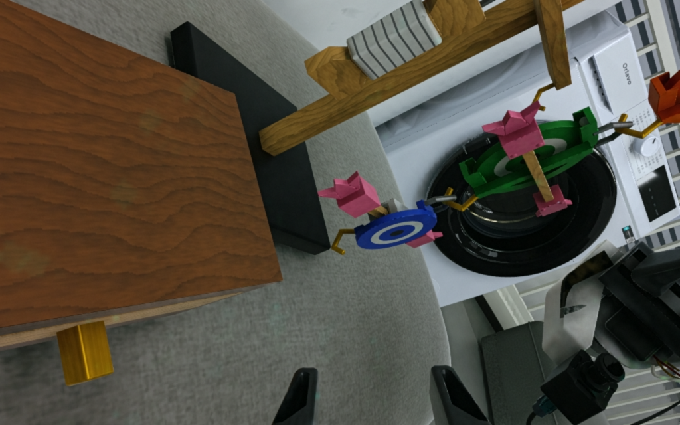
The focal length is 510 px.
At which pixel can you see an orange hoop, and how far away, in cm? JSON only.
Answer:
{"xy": [663, 100], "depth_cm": 22.1}

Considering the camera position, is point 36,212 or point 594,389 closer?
point 36,212

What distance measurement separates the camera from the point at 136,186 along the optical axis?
0.493ft

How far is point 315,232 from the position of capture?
348mm

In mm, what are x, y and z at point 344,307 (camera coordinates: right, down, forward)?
(4, 75, 400)

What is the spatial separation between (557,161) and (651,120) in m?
1.185

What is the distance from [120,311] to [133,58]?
0.275ft

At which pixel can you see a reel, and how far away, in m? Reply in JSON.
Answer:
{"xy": [414, 38], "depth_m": 0.225}

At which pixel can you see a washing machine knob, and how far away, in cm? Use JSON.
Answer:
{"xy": [639, 147], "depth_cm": 122.3}

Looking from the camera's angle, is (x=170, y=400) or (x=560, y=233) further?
(x=560, y=233)

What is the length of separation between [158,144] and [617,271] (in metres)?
0.293

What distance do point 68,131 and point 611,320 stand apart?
1.100 feet

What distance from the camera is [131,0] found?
0.298 m

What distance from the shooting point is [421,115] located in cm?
135.0

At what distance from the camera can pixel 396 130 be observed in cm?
135.6

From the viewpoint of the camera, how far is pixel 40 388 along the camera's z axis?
0.171 metres

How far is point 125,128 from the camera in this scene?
15.4 cm

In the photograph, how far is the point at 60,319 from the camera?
0.393 ft

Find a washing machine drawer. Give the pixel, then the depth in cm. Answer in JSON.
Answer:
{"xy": [607, 60], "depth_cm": 112.9}

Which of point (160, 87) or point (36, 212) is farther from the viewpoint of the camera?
point (160, 87)

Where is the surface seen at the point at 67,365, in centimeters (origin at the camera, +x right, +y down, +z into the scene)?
(-7.9, 4.4, 14.6)

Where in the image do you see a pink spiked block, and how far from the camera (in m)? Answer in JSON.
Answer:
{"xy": [358, 192], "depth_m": 0.235}
